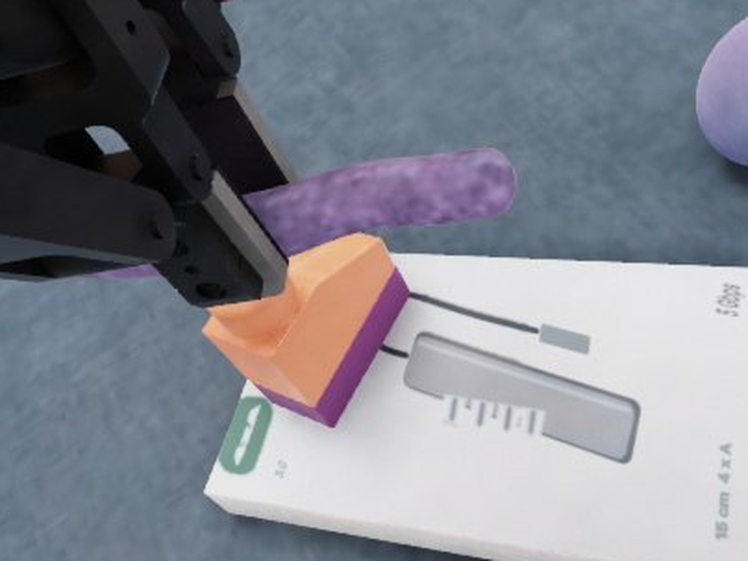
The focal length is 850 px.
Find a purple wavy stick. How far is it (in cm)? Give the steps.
Position in the image: (291, 219)
Edge pixels: (374, 161), (387, 227)
Apparent span = sqrt((387 - 374)**2 + (227 - 161)**2) = 67 px
Actual span ~ 1.5 cm
Depth = focal length * actual span / apparent span = 850 * 1.5 / 67 = 19.0 cm
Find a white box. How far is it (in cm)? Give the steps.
Position in the image: (545, 456)
Edge pixels: (487, 558), (540, 259)
Apparent span = sqrt((540 - 487)**2 + (558 - 259)**2) = 304 px
Actual span ~ 11.3 cm
Depth = focal length * actual span / apparent span = 850 * 11.3 / 304 = 31.6 cm
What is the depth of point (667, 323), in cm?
30.4
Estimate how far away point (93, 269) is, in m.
0.141
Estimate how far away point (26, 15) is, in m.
0.119
